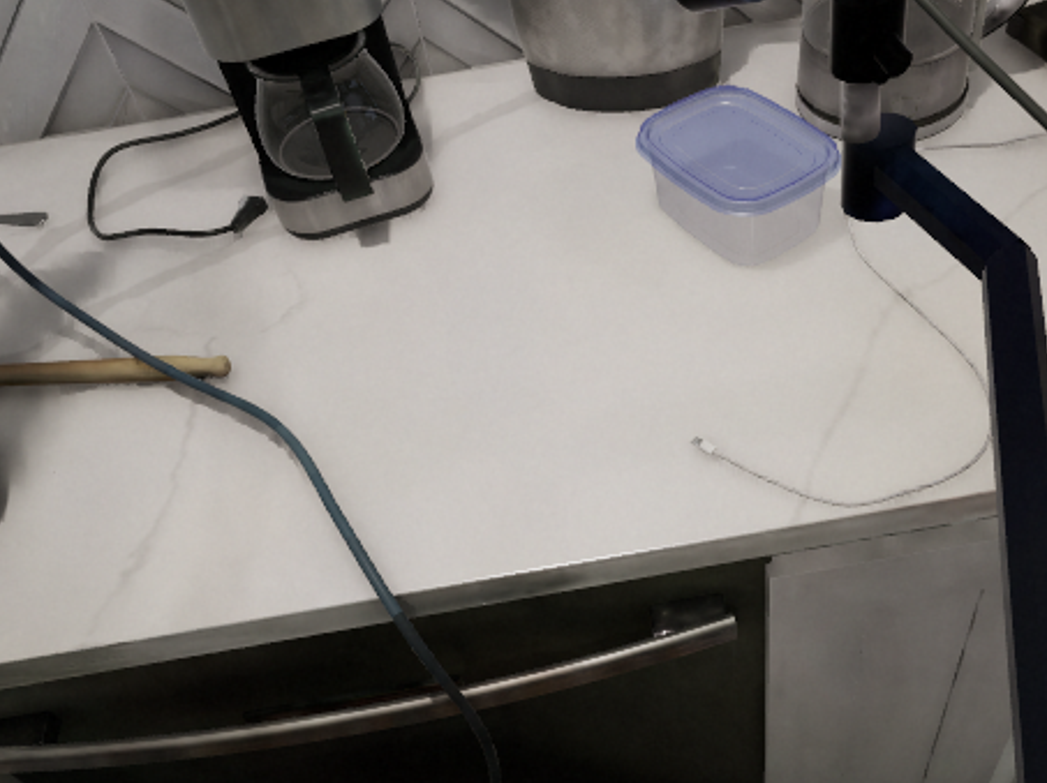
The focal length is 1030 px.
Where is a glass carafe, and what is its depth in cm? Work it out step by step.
Location: (359, 105)
Endpoints: (261, 140), (402, 102)
Size in pixels = √((402 − 261)² + (140 − 102)²) = 146 px
Actual size ≈ 12.3 cm
Depth = focal length × actual size ÷ size in pixels = 1030 × 12.3 ÷ 146 = 86.8 cm
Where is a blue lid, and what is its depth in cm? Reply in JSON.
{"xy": [763, 142], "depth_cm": 82.9}
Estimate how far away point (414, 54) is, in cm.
104.9
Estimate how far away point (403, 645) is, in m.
0.748
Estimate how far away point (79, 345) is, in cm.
85.0
